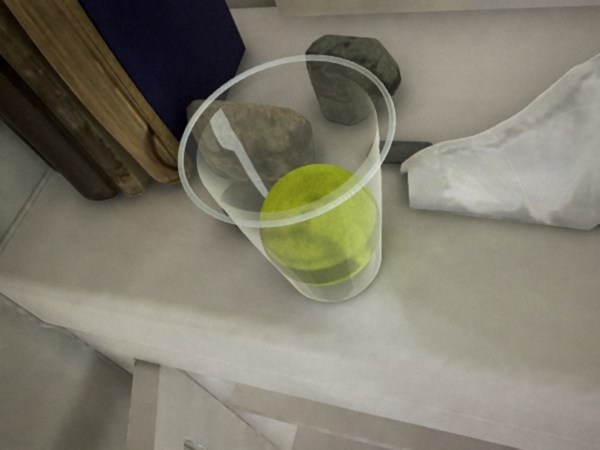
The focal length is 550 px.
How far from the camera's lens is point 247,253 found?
34.3 cm

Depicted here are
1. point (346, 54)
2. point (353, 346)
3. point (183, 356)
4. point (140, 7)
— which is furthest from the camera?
point (183, 356)

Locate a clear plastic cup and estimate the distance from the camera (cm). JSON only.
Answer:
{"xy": [267, 143], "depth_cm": 28.8}

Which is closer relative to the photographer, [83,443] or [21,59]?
[21,59]

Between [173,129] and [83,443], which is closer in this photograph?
[173,129]

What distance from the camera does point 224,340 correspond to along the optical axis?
34.0cm

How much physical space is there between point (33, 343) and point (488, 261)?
0.36 meters

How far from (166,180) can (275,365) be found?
148mm

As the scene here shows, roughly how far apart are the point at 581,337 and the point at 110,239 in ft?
0.97

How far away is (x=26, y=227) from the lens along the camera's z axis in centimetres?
41.0

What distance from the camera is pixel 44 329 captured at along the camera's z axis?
452 millimetres

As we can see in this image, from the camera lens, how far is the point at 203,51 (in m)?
0.40

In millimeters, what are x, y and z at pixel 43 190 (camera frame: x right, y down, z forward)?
(-200, -27, 428)

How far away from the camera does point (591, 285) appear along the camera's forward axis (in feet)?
0.91

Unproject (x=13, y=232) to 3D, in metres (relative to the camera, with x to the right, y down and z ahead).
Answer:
(-0.213, 0.005, 0.408)

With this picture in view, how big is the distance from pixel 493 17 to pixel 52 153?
1.069 feet

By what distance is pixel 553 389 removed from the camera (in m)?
0.26

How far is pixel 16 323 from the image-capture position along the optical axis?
425 mm
